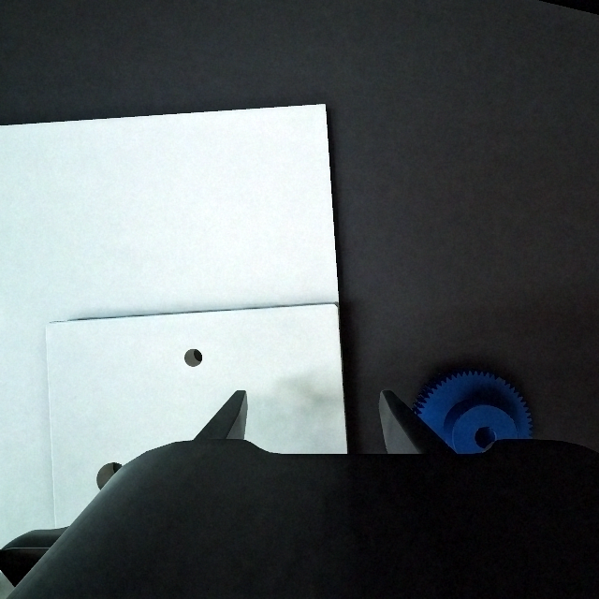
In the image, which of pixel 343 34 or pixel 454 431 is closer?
pixel 454 431

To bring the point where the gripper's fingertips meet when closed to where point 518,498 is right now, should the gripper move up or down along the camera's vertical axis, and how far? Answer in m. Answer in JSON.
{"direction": "up", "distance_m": 0.030}

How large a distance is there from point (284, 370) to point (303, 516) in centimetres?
14.4

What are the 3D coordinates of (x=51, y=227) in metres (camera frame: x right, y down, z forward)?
(-0.138, -0.040, 0.176)

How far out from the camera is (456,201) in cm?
18.1

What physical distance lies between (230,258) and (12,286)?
12.2 centimetres

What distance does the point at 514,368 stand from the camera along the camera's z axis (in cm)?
17.9

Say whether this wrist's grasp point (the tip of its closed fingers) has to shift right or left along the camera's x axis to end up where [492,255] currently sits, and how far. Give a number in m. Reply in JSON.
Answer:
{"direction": "right", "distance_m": 0.105}

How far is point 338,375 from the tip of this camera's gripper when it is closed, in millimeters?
29

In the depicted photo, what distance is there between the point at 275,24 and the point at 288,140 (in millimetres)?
73

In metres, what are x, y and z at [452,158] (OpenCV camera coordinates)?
(0.088, -0.081, 0.182)

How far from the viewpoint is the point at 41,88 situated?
0.184 meters

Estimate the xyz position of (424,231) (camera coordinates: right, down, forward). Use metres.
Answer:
(0.072, -0.039, 0.181)

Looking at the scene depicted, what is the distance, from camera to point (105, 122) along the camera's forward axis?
17.7cm

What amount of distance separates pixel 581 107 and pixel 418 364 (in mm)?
176

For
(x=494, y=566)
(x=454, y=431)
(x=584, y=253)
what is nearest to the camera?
(x=494, y=566)

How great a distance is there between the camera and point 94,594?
0.045 feet

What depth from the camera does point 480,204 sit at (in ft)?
0.595

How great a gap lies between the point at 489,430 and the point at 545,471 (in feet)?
0.567

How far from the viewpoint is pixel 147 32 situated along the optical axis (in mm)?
184

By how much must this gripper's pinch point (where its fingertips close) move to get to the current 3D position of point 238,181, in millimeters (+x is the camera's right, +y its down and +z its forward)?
(-40, -108, 42)

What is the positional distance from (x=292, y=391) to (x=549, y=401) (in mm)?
147

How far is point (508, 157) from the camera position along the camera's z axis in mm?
182

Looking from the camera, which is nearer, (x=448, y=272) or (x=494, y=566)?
(x=494, y=566)

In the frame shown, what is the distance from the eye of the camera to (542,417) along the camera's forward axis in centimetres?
17.9

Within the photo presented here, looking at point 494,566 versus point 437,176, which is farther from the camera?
point 437,176

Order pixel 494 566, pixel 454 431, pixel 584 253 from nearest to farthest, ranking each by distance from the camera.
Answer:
1. pixel 494 566
2. pixel 454 431
3. pixel 584 253
